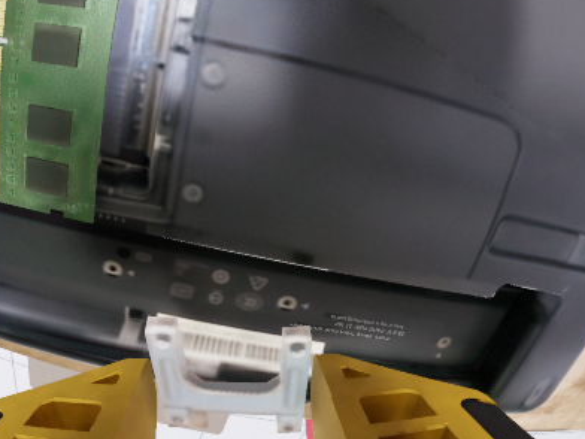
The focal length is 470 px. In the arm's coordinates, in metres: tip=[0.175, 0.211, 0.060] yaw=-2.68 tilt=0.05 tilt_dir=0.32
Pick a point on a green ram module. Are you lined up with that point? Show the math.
Green ram module: at (45, 144)
Where the gripper would land: (240, 247)
Offset right in the picture ≈ -0.047 m
Offset up in the picture ≈ 0.039 m
Picture right, in the arm's axes = (cos(yaw), sin(yaw)) = (cos(-2.68), sin(-2.68)) = (-0.895, -0.445)
Picture up, in the arm's axes = (-sin(yaw), cos(yaw)) = (0.445, -0.895)
Move = offset right × picture right + offset up × picture up = -0.047 × (-0.895, -0.445) + 0.039 × (0.445, -0.895) = (0.059, -0.014) m
New position = tip + move = (0.175, 0.211) + (0.059, -0.014) = (0.234, 0.197) m
Length of the move = √(0.059² + (-0.014)²) = 0.061 m
Lined up (within 0.02 m)? 0.061 ≥ 0.02, so no
